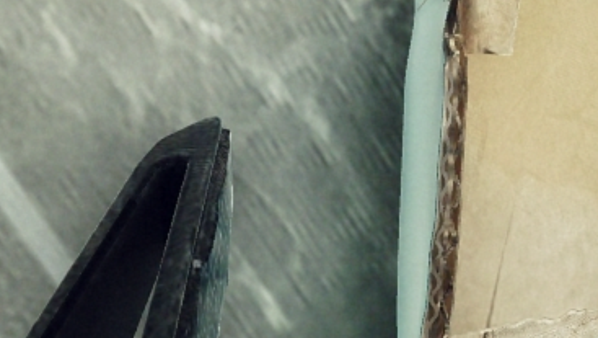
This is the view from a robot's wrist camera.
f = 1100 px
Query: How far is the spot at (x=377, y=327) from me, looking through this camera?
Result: 0.17 meters
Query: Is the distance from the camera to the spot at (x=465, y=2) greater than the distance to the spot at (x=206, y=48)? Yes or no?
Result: no
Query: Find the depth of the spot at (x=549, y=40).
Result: 0.17 meters
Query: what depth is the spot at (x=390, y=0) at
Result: 0.16 meters
